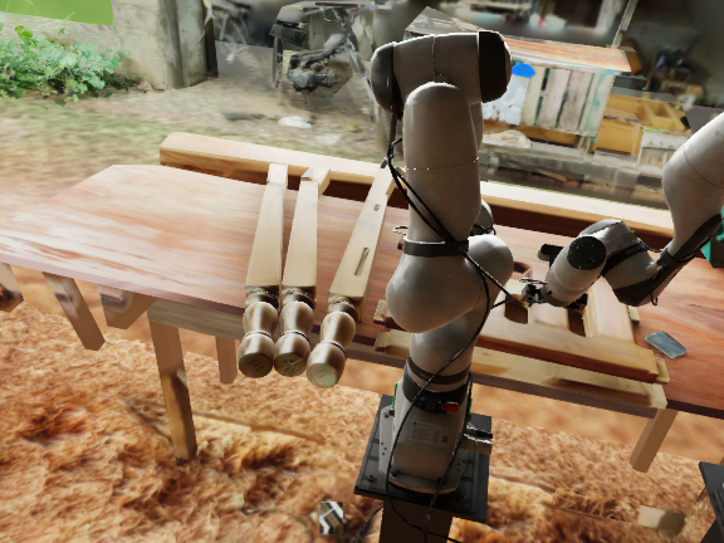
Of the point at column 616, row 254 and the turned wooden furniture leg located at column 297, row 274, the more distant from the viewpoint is the turned wooden furniture leg located at column 297, row 274.
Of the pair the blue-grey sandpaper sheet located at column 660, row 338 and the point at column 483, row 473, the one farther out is the blue-grey sandpaper sheet located at column 660, row 338.
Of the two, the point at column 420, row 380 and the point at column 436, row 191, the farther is the point at column 420, row 380.
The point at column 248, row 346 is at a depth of 1155 mm.
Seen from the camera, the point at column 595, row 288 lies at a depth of 1370 mm.
